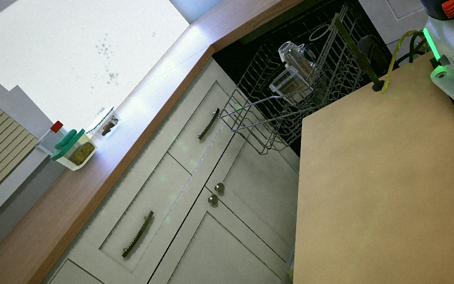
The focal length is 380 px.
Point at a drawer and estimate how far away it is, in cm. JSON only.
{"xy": [134, 234], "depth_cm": 105.7}
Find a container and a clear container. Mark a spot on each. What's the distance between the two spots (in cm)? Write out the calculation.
Container: at (80, 148), depth ≈ 135.0 cm
Clear container: at (55, 126), depth ≈ 146.0 cm
Offset across the image ≈ 16.1 cm
Depth offset = 146.0 - 135.0 = 11.0 cm
Total distance = √(offset across the image² + depth offset²) = √(16.1² + 11.0²) = 19.5 cm
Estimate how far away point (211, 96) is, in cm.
134.4
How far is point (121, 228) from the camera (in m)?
1.036
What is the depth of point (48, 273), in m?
0.870
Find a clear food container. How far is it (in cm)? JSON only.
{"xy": [93, 124], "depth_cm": 143.1}
